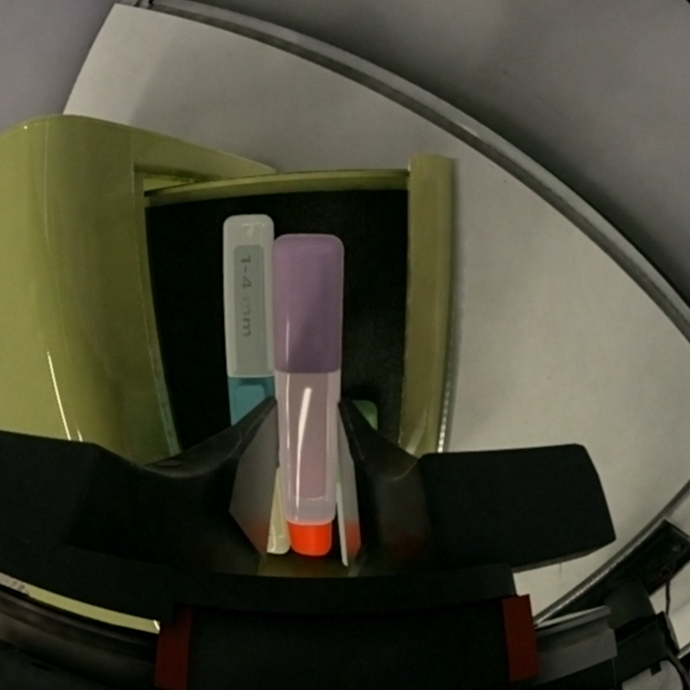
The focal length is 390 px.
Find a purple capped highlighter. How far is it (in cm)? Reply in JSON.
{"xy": [312, 499], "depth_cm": 14.8}
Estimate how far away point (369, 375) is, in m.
0.192
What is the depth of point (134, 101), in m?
0.249
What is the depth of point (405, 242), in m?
0.169
